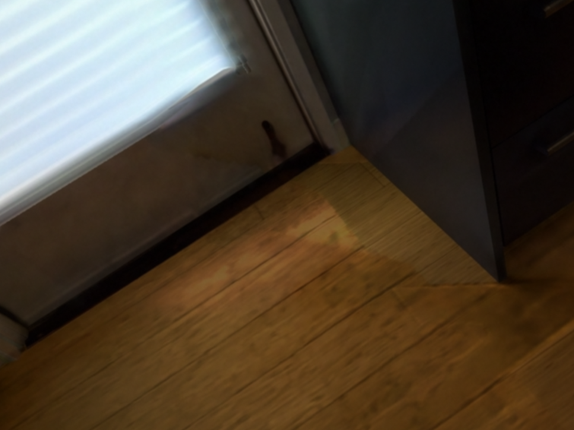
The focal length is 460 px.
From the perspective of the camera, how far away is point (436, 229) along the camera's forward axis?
40.50 inches

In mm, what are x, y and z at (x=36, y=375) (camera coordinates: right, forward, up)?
(-646, 1254, -417)

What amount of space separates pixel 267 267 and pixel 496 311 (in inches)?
21.49

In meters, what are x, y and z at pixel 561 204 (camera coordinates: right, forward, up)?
(0.499, 0.814, 0.019)

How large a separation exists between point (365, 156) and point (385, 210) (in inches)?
8.22

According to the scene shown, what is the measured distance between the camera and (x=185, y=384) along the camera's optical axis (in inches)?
41.02

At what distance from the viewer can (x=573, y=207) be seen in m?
0.92

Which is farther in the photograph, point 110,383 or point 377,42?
point 110,383

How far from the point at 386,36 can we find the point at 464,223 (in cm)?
38.4

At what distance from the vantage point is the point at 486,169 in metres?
0.68

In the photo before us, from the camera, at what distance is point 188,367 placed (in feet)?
3.50

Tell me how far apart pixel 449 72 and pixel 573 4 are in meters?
0.17

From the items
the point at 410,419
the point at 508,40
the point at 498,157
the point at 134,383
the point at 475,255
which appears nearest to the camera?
the point at 508,40

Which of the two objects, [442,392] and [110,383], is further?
[110,383]

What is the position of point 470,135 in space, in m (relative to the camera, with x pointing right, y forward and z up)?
(0.260, 0.641, 0.112)

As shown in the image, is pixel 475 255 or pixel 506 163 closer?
pixel 506 163

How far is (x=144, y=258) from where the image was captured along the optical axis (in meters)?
1.37

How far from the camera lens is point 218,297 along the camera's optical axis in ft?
3.83

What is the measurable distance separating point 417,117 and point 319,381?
53.6 cm

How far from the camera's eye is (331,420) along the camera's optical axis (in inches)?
33.67

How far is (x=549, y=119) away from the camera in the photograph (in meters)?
0.67

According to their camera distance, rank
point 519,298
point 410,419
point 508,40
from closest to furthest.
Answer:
point 508,40, point 410,419, point 519,298

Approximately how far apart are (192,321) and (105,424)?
0.924ft
